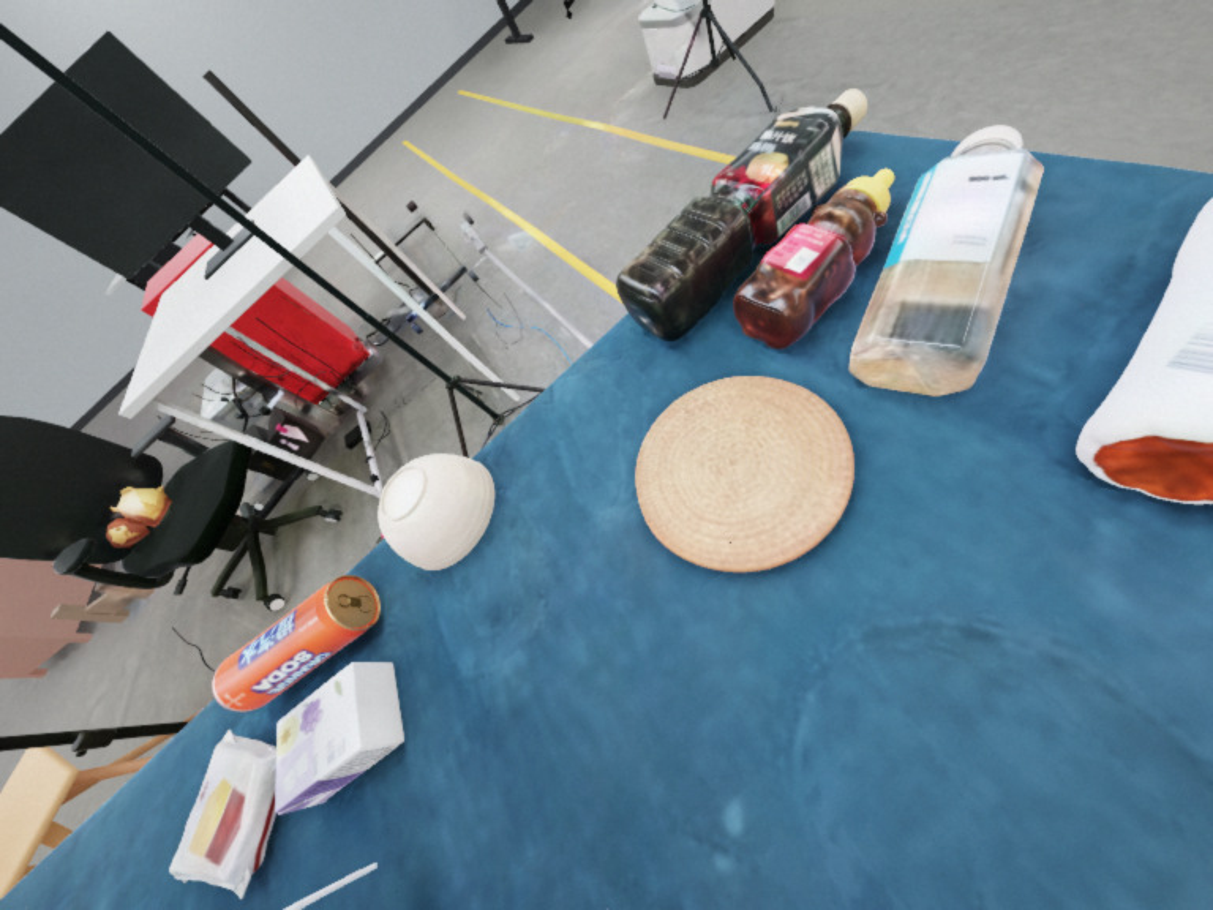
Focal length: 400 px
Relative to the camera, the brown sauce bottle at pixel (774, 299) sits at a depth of 295 millimetres.
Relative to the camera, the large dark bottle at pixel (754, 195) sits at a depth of 337 millimetres.
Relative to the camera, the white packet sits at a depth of 324 millimetres.
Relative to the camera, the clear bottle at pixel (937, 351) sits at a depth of 230 millimetres.
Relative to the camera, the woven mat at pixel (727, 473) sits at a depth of 291 millimetres.
